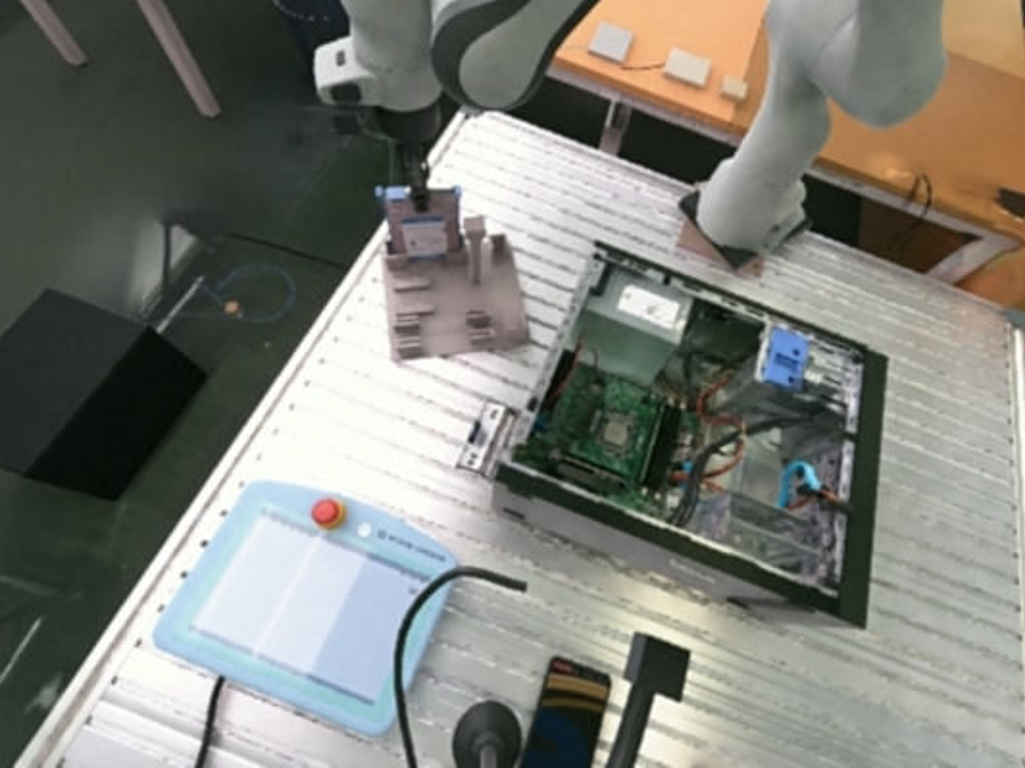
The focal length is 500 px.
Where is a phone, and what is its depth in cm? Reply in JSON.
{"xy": [564, 697], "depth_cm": 62.0}
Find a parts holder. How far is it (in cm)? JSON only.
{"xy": [470, 291], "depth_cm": 83.6}
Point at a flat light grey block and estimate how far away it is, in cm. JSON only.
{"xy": [604, 43], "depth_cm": 119.9}
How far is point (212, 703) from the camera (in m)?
0.56
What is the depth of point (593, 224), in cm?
94.7
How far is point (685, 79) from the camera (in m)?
1.18
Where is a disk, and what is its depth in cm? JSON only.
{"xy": [424, 228], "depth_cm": 76.1}
